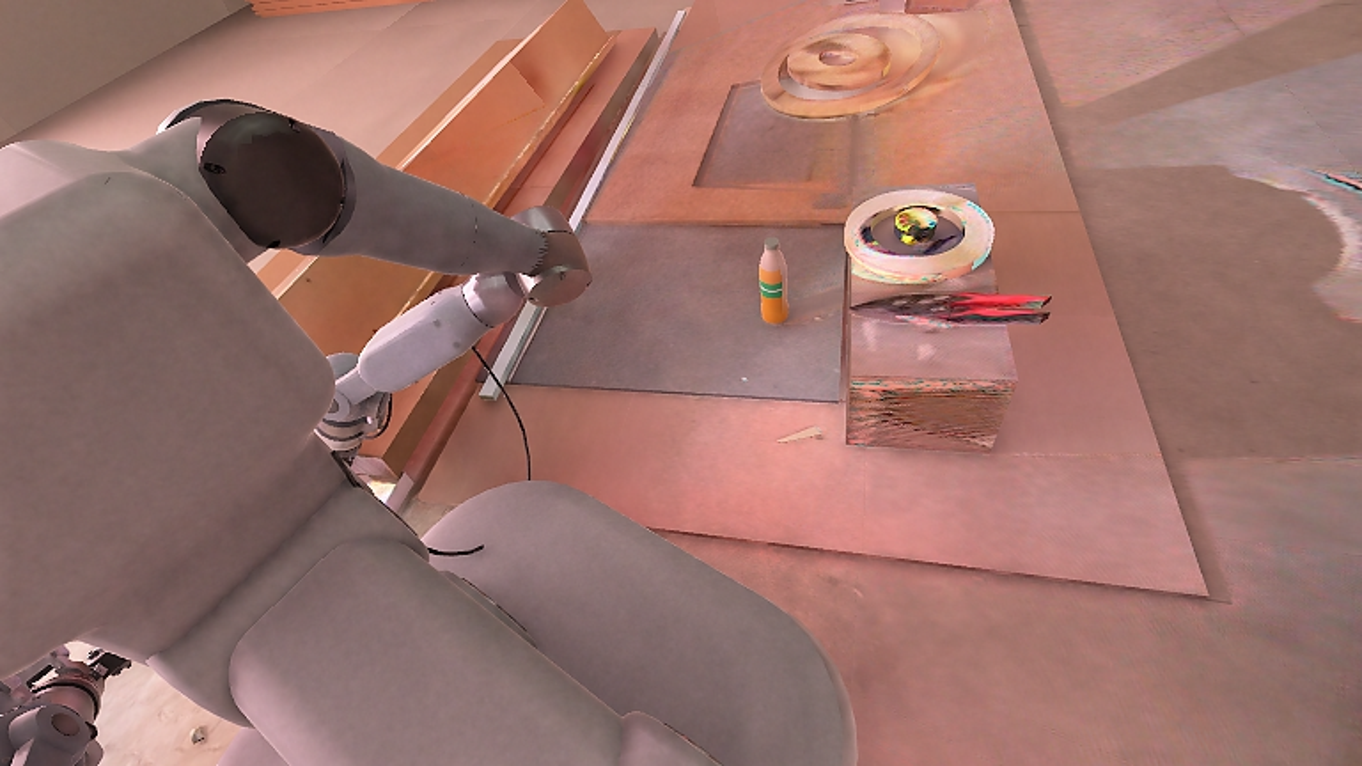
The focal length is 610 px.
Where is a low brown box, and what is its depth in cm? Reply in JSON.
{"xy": [891, 399], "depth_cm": 96.1}
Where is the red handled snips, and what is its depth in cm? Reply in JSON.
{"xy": [937, 309], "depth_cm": 97.7}
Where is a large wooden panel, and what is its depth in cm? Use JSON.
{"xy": [460, 140], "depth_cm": 158.2}
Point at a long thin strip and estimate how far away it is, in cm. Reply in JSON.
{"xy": [610, 148], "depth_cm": 186.4}
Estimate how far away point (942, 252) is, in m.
1.085
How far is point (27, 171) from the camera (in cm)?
37.1
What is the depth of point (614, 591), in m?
0.697
